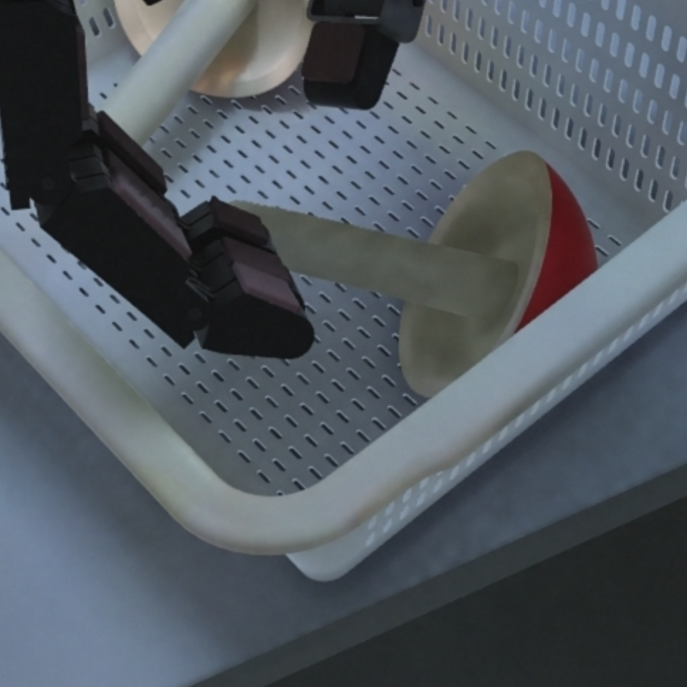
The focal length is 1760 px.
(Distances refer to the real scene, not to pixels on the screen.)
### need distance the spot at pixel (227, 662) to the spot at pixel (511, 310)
approximately 15.8cm

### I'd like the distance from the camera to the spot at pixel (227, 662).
approximately 60.7cm

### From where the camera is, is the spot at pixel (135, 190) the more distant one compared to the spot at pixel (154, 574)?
nope

